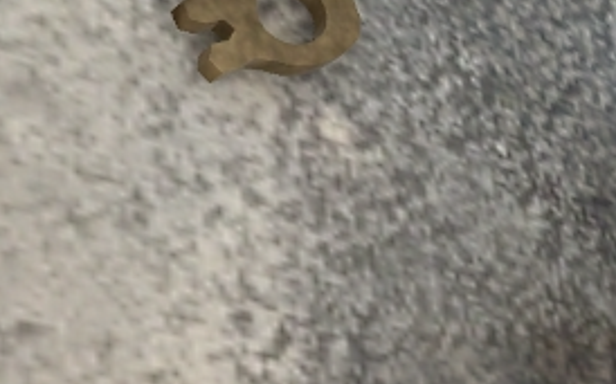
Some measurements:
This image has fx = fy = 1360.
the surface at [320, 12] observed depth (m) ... 0.324
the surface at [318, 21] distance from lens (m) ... 0.325
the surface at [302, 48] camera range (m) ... 0.313
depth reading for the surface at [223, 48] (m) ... 0.297
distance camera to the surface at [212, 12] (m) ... 0.299
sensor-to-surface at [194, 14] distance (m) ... 0.296
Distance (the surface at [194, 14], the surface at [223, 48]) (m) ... 0.009
